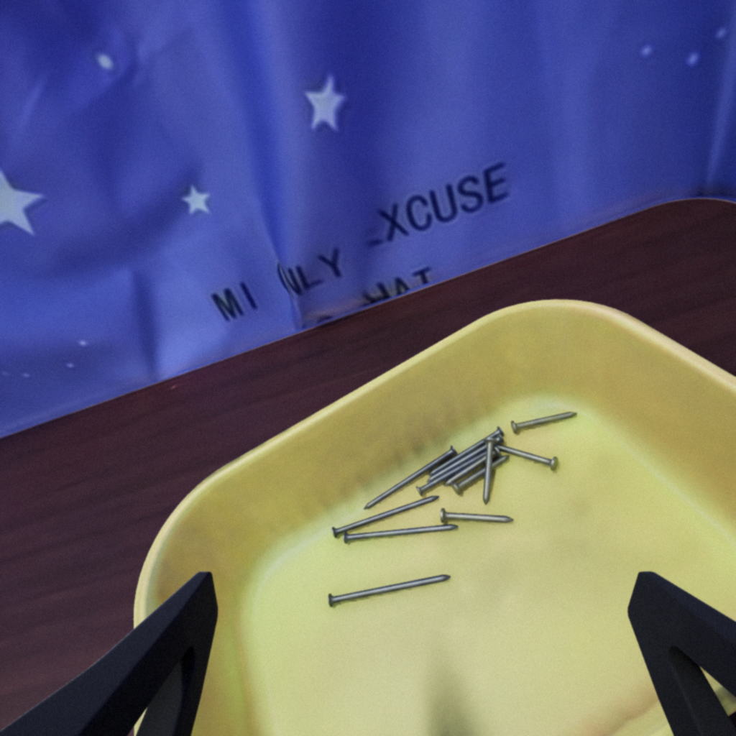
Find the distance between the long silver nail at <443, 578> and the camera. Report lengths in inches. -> 8.7 in
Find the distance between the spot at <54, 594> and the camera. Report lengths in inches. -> 11.8 in
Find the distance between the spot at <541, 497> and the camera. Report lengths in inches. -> 9.2 in
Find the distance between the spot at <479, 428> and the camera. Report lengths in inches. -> 10.6 in
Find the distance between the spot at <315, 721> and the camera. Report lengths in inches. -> 7.9 in
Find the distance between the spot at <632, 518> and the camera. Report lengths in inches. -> 8.4 in
